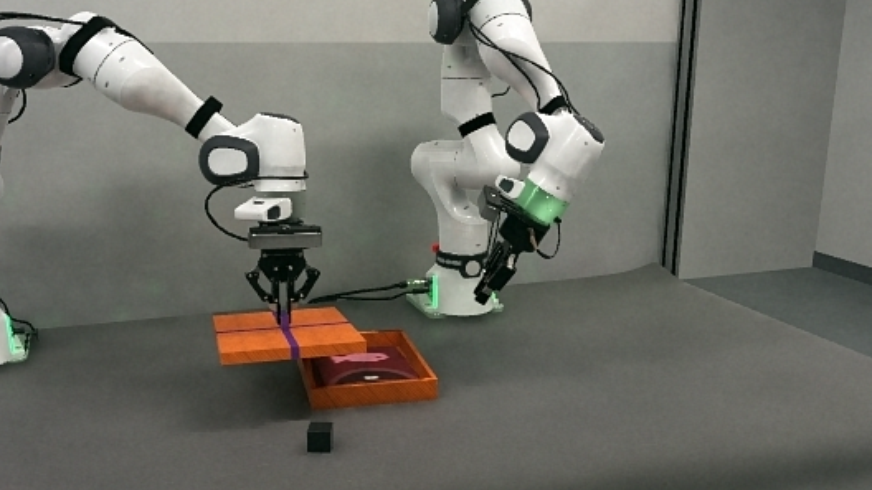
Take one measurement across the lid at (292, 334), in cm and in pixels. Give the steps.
Actual size ≈ 23.9 cm
Endpoints: (216, 340), (356, 330)
Apparent size = √((356 − 216)² + (340 − 330)²) = 140 px
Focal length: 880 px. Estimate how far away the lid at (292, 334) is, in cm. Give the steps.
Depth = focal length × actual size / apparent size = 880 × 23.9 / 140 = 150.2 cm
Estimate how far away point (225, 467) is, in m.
1.32
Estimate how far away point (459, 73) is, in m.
1.88
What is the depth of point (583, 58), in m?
2.25
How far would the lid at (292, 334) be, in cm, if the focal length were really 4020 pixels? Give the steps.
Depth = focal length × actual size / apparent size = 4020 × 23.9 / 140 = 686.3 cm
